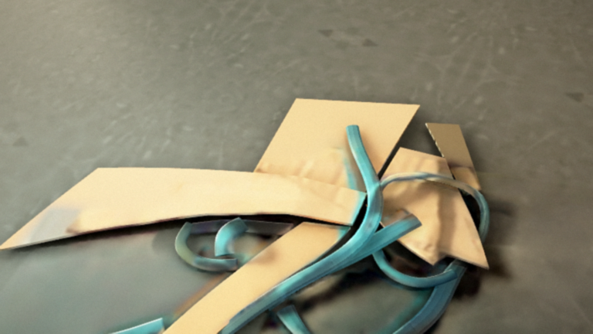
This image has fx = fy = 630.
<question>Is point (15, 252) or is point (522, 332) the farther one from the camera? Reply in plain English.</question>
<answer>Of the pair point (15, 252) and point (522, 332), the one farther out is point (15, 252).</answer>
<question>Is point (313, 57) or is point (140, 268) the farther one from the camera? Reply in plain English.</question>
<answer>Of the pair point (313, 57) and point (140, 268), the one farther out is point (313, 57).</answer>
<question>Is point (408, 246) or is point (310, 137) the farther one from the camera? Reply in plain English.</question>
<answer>Of the pair point (408, 246) and point (310, 137), the one farther out is point (310, 137).</answer>
